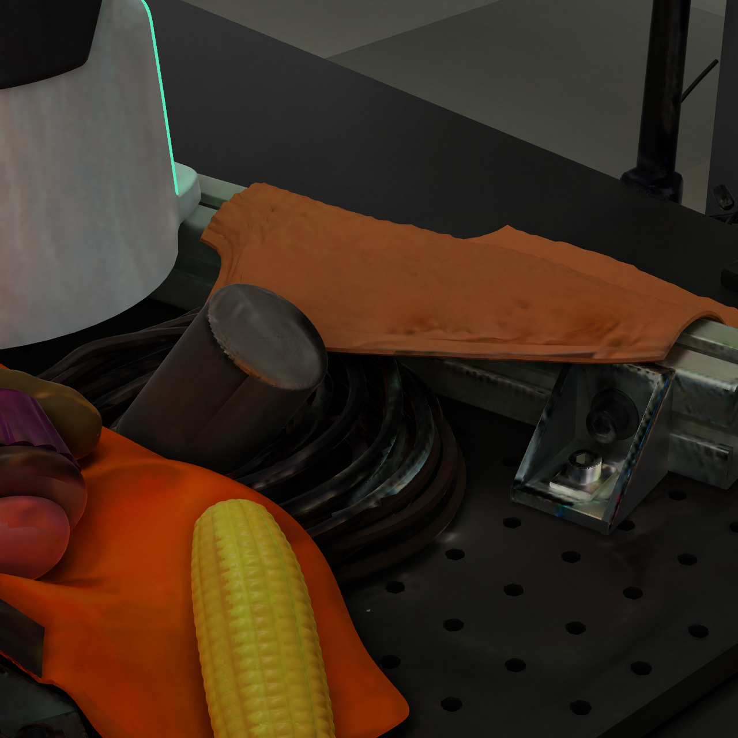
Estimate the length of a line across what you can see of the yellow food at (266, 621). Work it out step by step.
Actual size ≈ 3.1 cm
Edges: (196, 633), (313, 613)
Apparent size = √((313 − 196)² + (633 − 613)²) = 119 px
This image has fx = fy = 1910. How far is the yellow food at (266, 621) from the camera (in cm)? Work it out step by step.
Distance = focal length × actual size ÷ apparent size = 1910 × 3.1 ÷ 119 = 49.8 cm
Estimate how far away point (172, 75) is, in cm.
98.6
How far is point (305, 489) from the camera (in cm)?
62.7
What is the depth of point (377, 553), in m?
0.581
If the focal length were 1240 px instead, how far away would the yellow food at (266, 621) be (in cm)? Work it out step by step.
Distance = focal length × actual size ÷ apparent size = 1240 × 3.1 ÷ 119 = 32.3 cm
